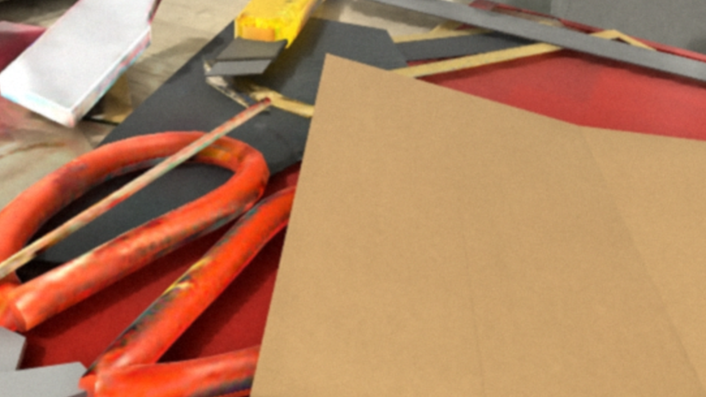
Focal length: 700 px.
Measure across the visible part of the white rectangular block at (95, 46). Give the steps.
Physical size ~ 3.1 cm
Opposite edges: (63, 14), (123, 74)
Size in the image = sqrt((123 - 63)**2 + (74 - 14)**2) = 85 px
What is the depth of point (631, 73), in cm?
34.5
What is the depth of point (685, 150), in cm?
27.2
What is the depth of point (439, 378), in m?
0.141
